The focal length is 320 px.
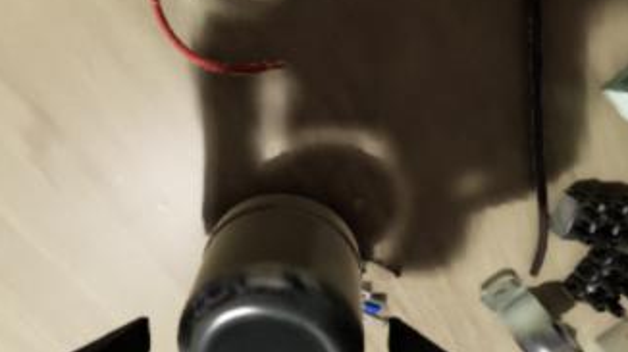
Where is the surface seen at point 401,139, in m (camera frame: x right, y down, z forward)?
(0.037, -0.017, 0.136)

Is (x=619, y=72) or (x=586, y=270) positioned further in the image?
(x=586, y=270)

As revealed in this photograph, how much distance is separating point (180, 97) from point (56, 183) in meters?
0.072

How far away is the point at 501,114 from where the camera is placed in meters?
0.133

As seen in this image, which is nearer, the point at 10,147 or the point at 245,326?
the point at 245,326

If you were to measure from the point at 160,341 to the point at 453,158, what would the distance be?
18.2 centimetres

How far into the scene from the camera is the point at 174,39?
0.089 m

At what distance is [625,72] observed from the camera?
125mm

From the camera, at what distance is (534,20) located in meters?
0.112

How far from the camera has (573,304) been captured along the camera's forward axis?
0.184 metres

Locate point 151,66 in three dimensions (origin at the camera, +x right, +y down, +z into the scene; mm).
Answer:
(-65, -44, 116)

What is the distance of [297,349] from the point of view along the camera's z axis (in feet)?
0.352

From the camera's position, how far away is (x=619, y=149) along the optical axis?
0.143 m

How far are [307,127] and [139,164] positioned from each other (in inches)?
2.97

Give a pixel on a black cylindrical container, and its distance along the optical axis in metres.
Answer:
(253, 287), 0.100 metres

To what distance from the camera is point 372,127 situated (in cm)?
13.3

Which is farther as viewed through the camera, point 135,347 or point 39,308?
point 39,308
